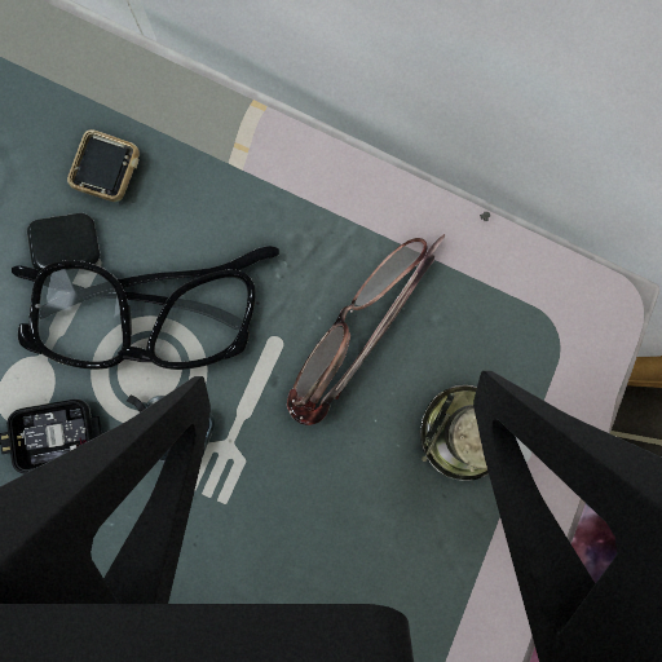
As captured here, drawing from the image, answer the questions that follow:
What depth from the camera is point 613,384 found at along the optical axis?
0.302 metres

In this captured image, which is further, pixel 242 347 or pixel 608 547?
pixel 608 547

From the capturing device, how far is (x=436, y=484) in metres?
0.283

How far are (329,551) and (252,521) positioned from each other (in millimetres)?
54

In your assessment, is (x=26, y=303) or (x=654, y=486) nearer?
(x=654, y=486)

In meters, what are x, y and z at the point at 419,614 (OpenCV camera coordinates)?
(0.059, 0.188, 0.275)

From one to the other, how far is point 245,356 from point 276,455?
2.72 inches

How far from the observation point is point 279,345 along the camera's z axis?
28.0 cm

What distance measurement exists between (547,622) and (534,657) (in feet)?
2.689

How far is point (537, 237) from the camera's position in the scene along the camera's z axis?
30.5 cm

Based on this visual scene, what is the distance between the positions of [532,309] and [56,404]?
323mm

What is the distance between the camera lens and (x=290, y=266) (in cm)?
28.5

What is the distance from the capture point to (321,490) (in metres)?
0.275

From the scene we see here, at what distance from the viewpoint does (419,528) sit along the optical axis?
0.280 metres

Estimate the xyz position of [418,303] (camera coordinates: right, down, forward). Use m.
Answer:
(0.062, -0.020, 0.292)

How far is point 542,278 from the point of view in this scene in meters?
0.303

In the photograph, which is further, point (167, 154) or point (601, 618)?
point (167, 154)
